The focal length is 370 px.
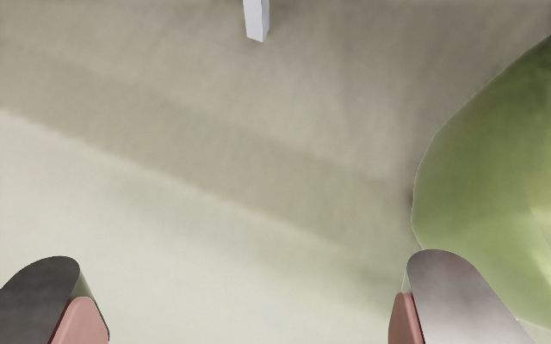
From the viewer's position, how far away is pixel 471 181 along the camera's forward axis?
45.3 cm

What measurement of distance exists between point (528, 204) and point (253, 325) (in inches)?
20.20

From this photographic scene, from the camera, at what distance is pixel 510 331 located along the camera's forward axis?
92 mm

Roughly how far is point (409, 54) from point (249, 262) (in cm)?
57.7

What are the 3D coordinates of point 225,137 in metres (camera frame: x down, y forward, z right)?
(-0.074, 0.789, -0.105)

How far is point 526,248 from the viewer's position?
1.262 feet

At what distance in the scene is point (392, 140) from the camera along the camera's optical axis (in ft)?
2.594

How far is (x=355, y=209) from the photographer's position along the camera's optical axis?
757mm

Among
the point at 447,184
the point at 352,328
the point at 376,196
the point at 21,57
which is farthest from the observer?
the point at 21,57

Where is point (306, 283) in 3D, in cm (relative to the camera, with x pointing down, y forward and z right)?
(21.7, 72.3, 6.1)

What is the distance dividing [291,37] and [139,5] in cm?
36.1

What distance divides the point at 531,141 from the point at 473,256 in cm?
16.7

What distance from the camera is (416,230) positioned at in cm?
65.6

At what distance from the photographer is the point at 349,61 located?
0.832 metres

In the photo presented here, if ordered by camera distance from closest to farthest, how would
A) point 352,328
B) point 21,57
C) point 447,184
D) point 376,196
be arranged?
point 447,184 < point 352,328 < point 376,196 < point 21,57

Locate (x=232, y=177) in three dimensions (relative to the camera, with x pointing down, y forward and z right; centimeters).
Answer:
(1.2, 76.9, -9.0)

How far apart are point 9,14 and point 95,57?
23.3 cm

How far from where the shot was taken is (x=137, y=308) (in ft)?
2.330

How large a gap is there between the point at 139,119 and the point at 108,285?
1.126 feet

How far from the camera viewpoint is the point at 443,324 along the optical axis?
9.4 cm

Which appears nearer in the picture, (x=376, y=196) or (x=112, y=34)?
(x=376, y=196)

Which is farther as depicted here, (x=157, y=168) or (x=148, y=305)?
(x=157, y=168)

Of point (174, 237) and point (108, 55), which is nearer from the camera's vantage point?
point (174, 237)
